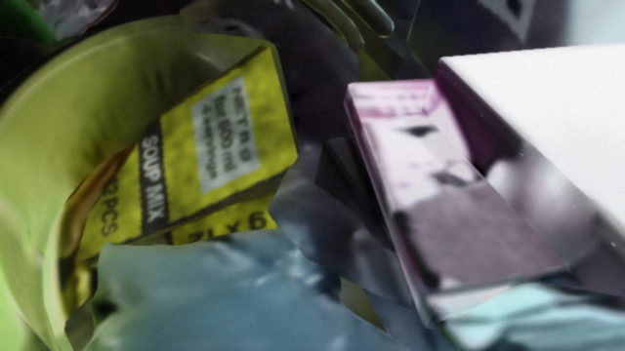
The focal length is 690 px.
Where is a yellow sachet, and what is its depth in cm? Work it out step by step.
Pixel: (241, 147)
Opposite edges: (81, 239), (284, 101)
Apparent size = sqrt((284 - 81)^2 + (239 - 101)^2) = 245 px
Actual size ≈ 11.2 cm
Depth = focal length * actual size / apparent size = 690 * 11.2 / 245 = 31.5 cm
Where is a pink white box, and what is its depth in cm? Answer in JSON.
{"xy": [453, 248], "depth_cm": 20.0}
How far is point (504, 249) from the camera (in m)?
0.203
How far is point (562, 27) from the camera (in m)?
0.266
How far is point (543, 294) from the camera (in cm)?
18.4
